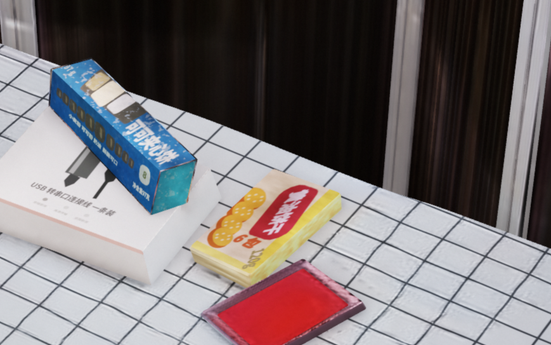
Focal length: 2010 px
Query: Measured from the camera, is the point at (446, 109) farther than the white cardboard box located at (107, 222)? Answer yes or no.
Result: yes
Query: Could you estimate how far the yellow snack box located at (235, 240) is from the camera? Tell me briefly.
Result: Roughly 2.04 m from the viewpoint.
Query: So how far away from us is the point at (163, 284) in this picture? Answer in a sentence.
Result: It's 2.02 m away.
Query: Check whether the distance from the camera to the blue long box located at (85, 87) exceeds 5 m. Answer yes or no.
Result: no
